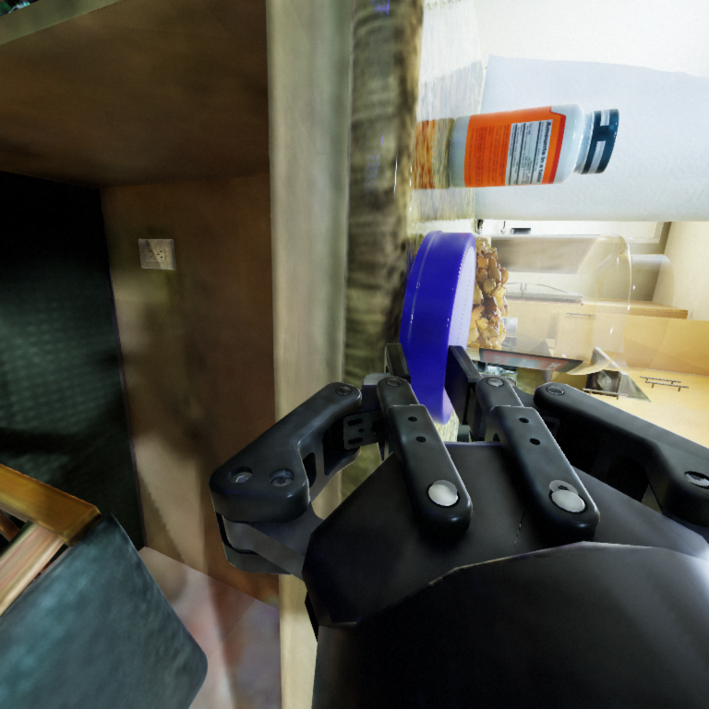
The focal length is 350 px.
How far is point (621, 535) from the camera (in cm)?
7.1
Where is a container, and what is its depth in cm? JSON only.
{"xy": [536, 299], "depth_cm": 29.4}
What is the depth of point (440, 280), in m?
0.164
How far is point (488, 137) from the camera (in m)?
0.250
